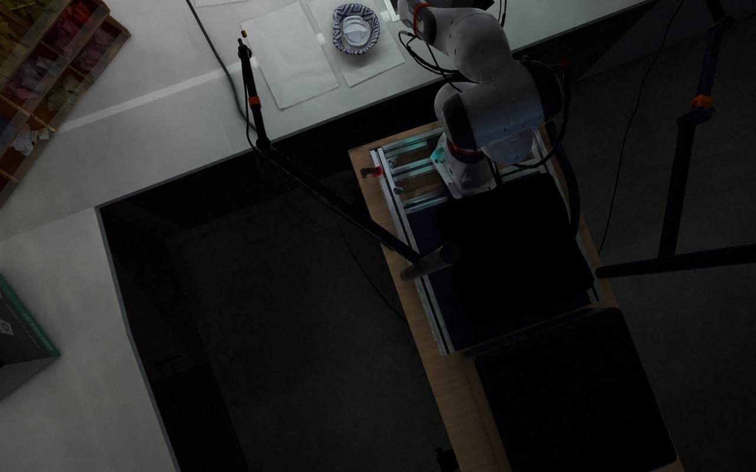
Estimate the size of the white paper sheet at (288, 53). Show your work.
Physical span ≈ 27.8 cm
Edges: (270, 13), (309, 97)
Apparent span = √((309 − 270)² + (97 − 13)²) = 93 px
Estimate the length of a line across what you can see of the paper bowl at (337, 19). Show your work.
Physical span ≈ 13.2 cm
Edges: (333, 29), (379, 29)
Apparent span = 379 − 333 = 46 px
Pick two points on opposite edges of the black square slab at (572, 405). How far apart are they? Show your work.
Physical span ≈ 43.7 cm
Edges: (489, 435), (648, 379)
Apparent span = √((648 − 489)² + (435 − 379)²) = 169 px
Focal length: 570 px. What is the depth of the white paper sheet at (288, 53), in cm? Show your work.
Depth = focal length × physical span ÷ apparent span = 570 × 27.8 ÷ 93 = 170.4 cm
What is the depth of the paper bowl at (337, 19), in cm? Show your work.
Depth = focal length × physical span ÷ apparent span = 570 × 13.2 ÷ 46 = 163.6 cm
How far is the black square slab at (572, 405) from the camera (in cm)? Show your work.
Depth = focal length × physical span ÷ apparent span = 570 × 43.7 ÷ 169 = 147.4 cm
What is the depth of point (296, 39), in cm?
164.0
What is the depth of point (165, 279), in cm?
208.2
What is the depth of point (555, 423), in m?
1.444
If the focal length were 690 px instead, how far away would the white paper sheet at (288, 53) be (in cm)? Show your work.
Depth = focal length × physical span ÷ apparent span = 690 × 27.8 ÷ 93 = 206.3 cm
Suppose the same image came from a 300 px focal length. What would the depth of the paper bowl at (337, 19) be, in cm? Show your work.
Depth = focal length × physical span ÷ apparent span = 300 × 13.2 ÷ 46 = 86.1 cm
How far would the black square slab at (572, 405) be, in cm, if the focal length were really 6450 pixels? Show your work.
Depth = focal length × physical span ÷ apparent span = 6450 × 43.7 ÷ 169 = 1667.8 cm
